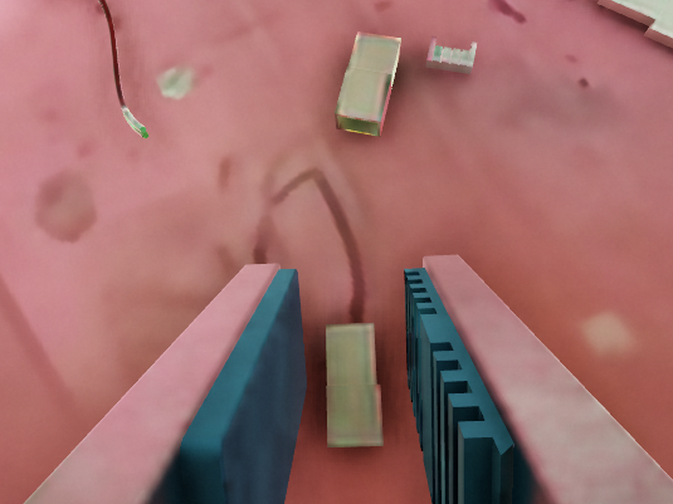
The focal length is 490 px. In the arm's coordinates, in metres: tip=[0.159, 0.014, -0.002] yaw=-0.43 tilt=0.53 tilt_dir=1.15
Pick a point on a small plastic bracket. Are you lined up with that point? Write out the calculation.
Small plastic bracket: at (453, 55)
Where the gripper would land: (357, 338)
Offset right in the picture ≈ 0.027 m
Offset up in the picture ≈ 0.068 m
Picture right, in the arm's axes = (cos(yaw), sin(yaw)) = (cos(-0.43), sin(-0.43)) = (0.909, -0.417)
Picture up, in the arm's axes = (-sin(yaw), cos(yaw)) = (0.417, 0.909)
Move = offset right × picture right + offset up × picture up = 0.027 × (0.909, -0.417) + 0.068 × (0.417, 0.909) = (0.053, 0.051) m
Goal = tip + move = (0.159, 0.014) + (0.053, 0.051) = (0.212, 0.065) m
Distance to move = √(0.053² + 0.051²) = 0.074 m
Lined up (within 0.02 m)? 0.074 ≥ 0.02, so no
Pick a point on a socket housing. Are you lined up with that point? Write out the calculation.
Socket housing: at (347, 399)
Where the gripper would land: (357, 338)
Offset right in the picture ≈ -0.002 m
Offset up in the picture ≈ -0.012 m
Picture right, in the arm's axes = (cos(yaw), sin(yaw)) = (cos(-0.43), sin(-0.43)) = (0.909, -0.417)
Picture up, in the arm's axes = (-sin(yaw), cos(yaw)) = (0.417, 0.909)
Move = offset right × picture right + offset up × picture up = -0.002 × (0.909, -0.417) + (-0.012) × (0.417, 0.909) = (-0.007, -0.010) m
Goal = tip + move = (0.159, 0.014) + (-0.007, -0.010) = (0.152, 0.004) m
Distance to move = √((-0.007)² + (-0.010)²) = 0.012 m
Lined up (within 0.02 m)? 0.012 < 0.02, so yes
